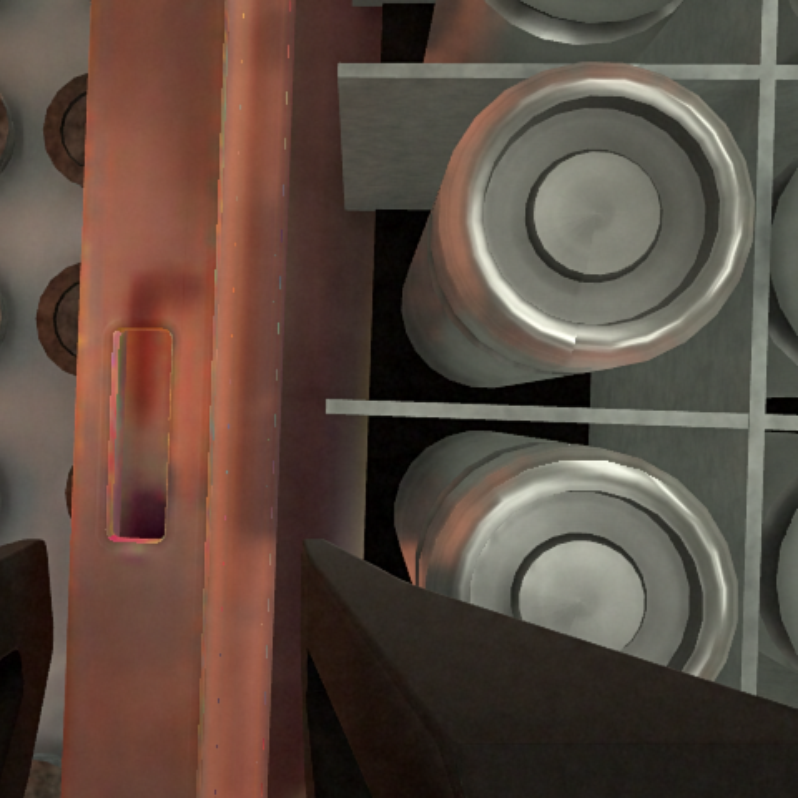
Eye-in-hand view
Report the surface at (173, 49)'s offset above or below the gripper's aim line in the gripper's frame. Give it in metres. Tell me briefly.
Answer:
Roughly 0.060 m up.
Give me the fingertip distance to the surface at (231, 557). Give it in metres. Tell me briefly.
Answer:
Around 0.009 m to the surface at (231, 557).
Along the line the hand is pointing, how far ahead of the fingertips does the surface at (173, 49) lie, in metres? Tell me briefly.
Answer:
Estimated 0.006 m.
